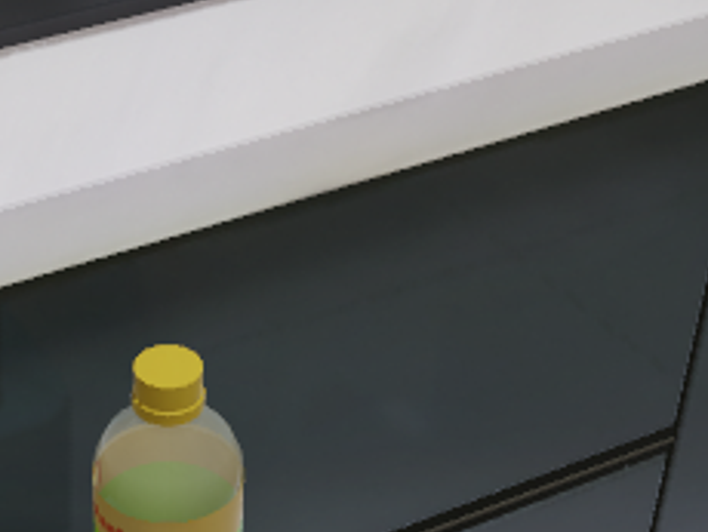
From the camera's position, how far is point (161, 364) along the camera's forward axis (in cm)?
77.3

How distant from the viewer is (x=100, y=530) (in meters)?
0.807

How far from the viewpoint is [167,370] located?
2.527ft

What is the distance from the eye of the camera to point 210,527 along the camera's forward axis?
0.792 m
